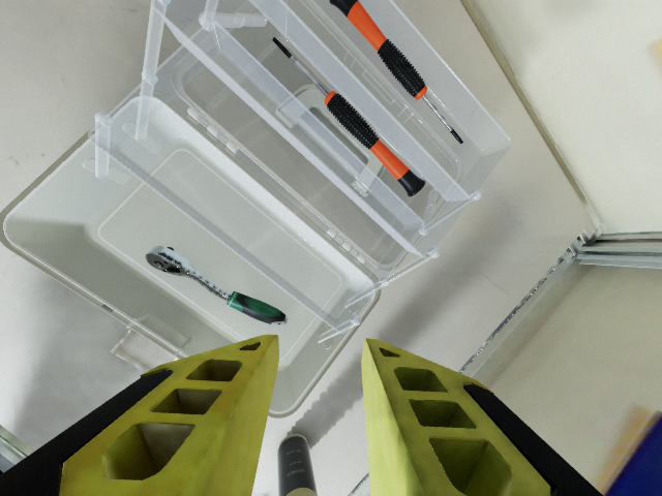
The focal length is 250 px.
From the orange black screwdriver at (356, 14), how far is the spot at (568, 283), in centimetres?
approx. 52.1 cm
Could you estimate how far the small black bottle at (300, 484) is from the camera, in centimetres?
approx. 22.8 cm
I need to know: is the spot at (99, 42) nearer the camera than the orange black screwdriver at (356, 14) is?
no
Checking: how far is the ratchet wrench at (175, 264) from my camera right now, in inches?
approx. 9.4 in
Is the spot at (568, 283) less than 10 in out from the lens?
no
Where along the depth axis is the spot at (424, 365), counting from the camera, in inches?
approx. 2.7 in
